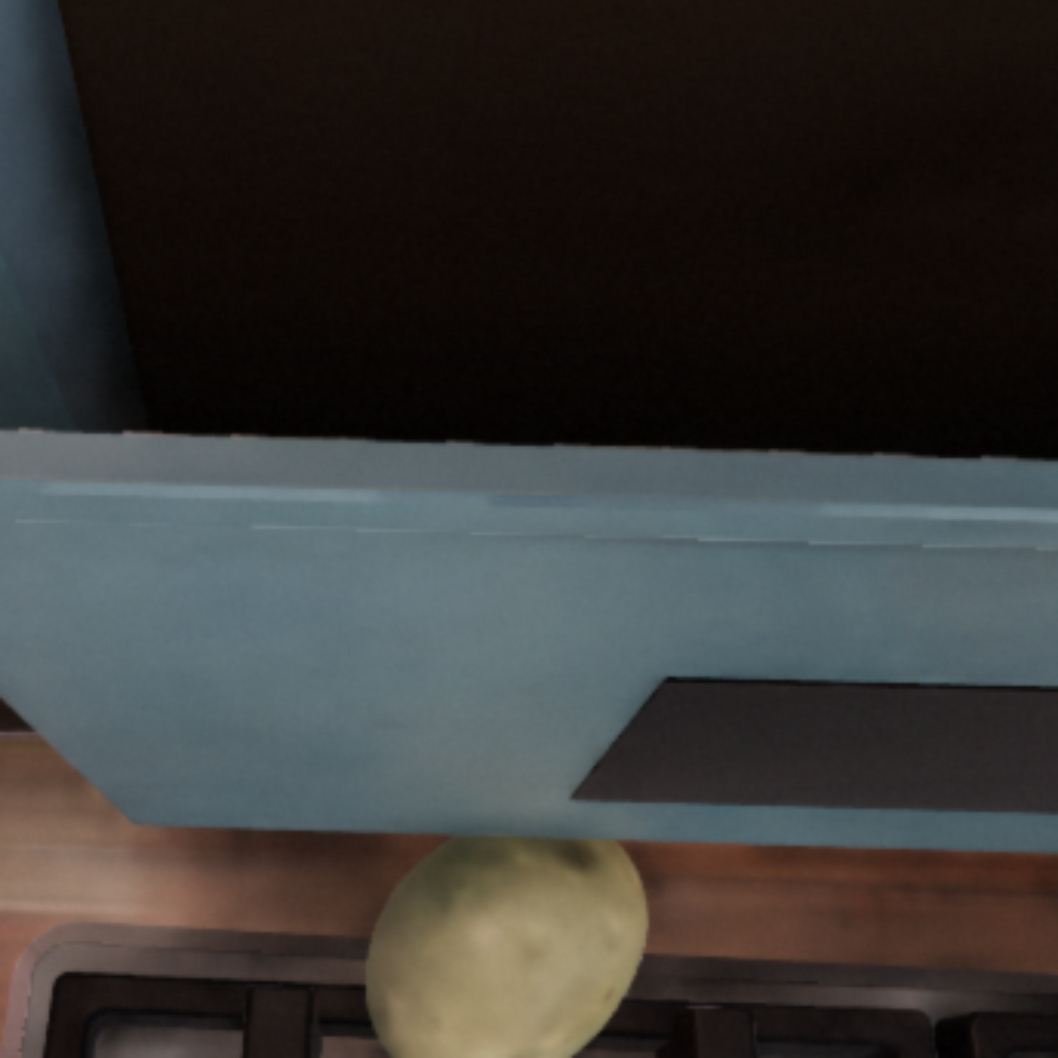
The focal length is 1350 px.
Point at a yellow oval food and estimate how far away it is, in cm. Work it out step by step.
Location: (481, 1013)
Opposite edges: (366, 964), (638, 964)
Span in the image = 638 - 366 = 272 px
Real span: about 3.7 cm
Depth = focal length * real span / span in the image = 1350 * 3.7 / 272 = 18.4 cm
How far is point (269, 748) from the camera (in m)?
0.144
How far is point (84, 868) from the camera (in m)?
0.234
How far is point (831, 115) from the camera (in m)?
0.101
